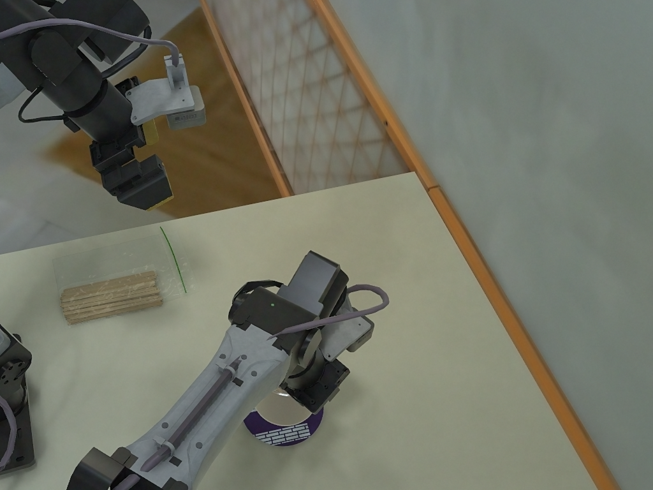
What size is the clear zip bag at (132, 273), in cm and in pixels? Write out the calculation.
Actual span ≈ 20.3 cm
Opposite edges: (59, 296), (188, 257)
Apparent span = √((188 − 59)² + (296 − 257)²) = 135 px
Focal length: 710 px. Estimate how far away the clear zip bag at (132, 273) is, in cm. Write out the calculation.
Depth = focal length × actual span ÷ apparent span = 710 × 20.3 ÷ 135 = 106.8 cm
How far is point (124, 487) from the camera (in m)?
0.525
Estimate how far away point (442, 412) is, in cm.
104.1
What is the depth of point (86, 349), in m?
1.040
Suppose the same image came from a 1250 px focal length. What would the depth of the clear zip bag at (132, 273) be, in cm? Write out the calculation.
Depth = focal length × actual span ÷ apparent span = 1250 × 20.3 ÷ 135 = 188.0 cm
